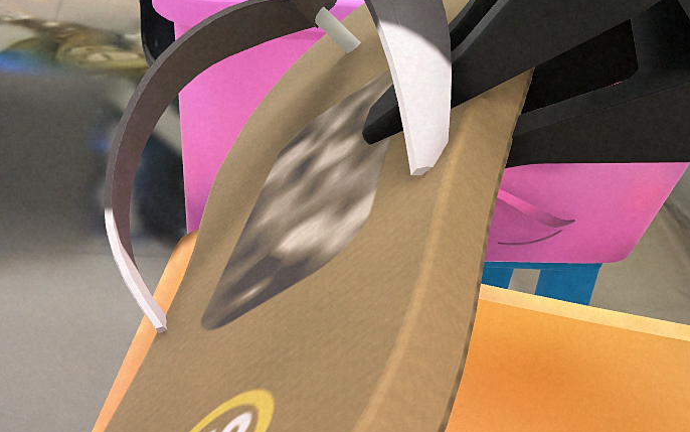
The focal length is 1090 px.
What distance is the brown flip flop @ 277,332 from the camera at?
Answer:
19.2 centimetres
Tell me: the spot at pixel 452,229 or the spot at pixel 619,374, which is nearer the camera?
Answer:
The spot at pixel 452,229
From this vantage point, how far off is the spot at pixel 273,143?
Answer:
30.2 centimetres
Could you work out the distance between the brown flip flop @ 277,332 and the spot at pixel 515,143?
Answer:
6.9 centimetres
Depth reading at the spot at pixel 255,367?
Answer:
18.6 centimetres
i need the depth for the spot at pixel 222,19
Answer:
28.8 centimetres
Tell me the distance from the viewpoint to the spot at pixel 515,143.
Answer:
22.6 centimetres
